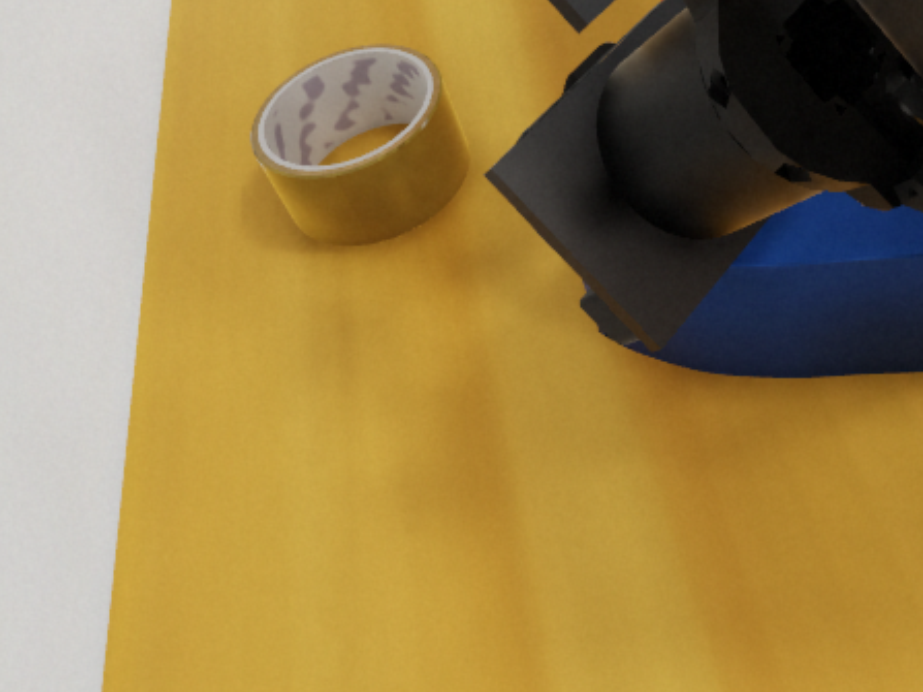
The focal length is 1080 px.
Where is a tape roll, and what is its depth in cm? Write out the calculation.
Position in the image: (393, 209)
Endpoints: (274, 189), (452, 101)
Span in pixels = sqrt((452 - 274)**2 + (189 - 101)**2) = 199 px
Real span ~ 8.8 cm
Depth = focal length * real span / span in pixels = 1080 * 8.8 / 199 = 47.8 cm
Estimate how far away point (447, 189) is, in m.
0.49
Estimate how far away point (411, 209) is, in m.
0.48
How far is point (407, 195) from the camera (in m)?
0.48
